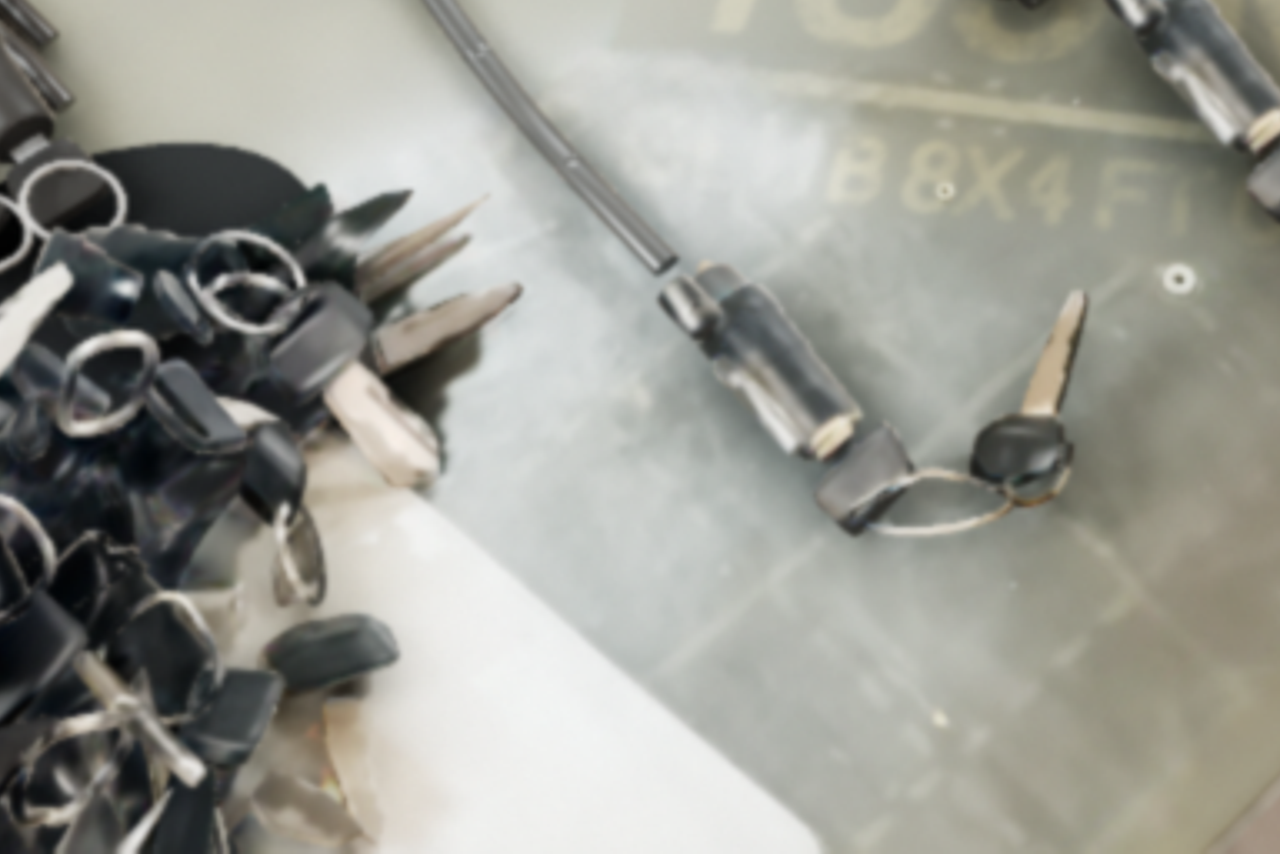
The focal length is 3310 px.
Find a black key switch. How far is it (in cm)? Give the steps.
Pixel: (711, 318)
Edges: (695, 276), (839, 449)
Size in pixels = √((839 - 695)² + (449 - 276)²) = 225 px
Actual size ≈ 5.1 cm
Distance from the camera = focal length × actual size / size in pixels = 3310 × 5.1 / 225 = 75.0 cm
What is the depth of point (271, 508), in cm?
70.2
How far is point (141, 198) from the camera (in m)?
0.76
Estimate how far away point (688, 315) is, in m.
0.73
